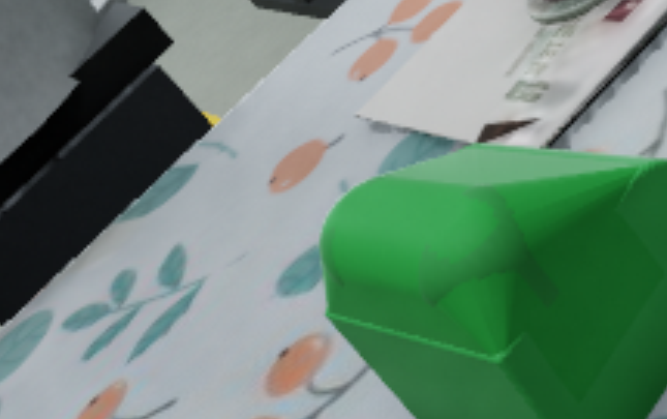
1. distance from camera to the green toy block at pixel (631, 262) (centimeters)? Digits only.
26.5
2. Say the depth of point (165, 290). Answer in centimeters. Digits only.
46.0
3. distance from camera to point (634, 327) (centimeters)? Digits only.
26.7
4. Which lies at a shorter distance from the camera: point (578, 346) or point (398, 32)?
point (578, 346)
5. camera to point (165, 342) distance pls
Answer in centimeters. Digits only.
43.2
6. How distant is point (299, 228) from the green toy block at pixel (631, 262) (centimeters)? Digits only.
18.1
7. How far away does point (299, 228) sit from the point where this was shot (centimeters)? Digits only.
43.2
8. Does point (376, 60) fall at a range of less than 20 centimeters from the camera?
No
